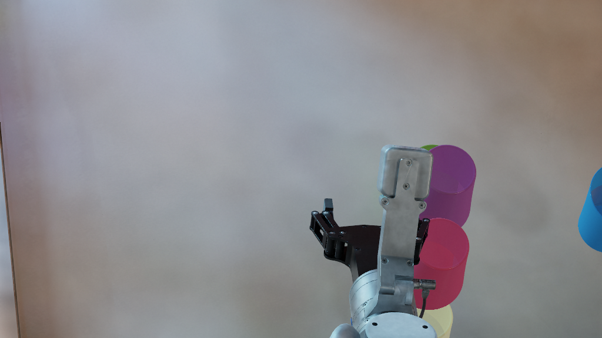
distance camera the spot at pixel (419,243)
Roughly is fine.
Roughly 5 feet from the viewpoint.
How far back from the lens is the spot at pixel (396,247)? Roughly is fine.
It's roughly 4 feet from the lens.
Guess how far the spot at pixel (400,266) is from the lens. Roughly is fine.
It's roughly 4 feet from the lens.
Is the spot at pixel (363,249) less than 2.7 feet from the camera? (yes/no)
No
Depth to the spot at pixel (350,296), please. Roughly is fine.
Maybe 5 feet.
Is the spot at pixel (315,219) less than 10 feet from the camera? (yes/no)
Yes
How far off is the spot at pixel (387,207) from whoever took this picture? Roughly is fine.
Maybe 4 feet.
